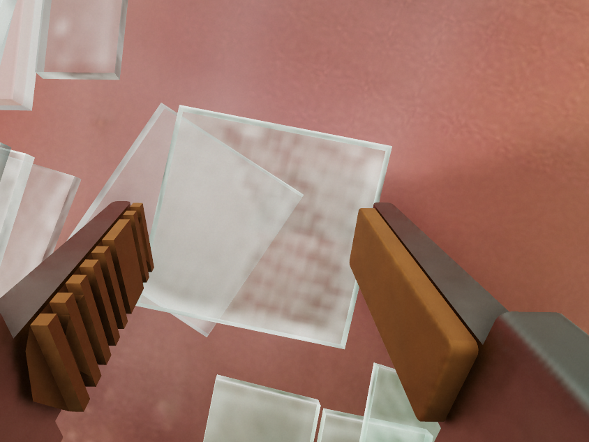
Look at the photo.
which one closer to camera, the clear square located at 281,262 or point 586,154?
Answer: the clear square located at 281,262
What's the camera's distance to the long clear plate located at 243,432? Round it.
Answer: 9 centimetres
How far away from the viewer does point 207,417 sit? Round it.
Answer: 9 centimetres
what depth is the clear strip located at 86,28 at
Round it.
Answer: 9 centimetres
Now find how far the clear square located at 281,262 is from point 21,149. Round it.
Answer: 9 centimetres
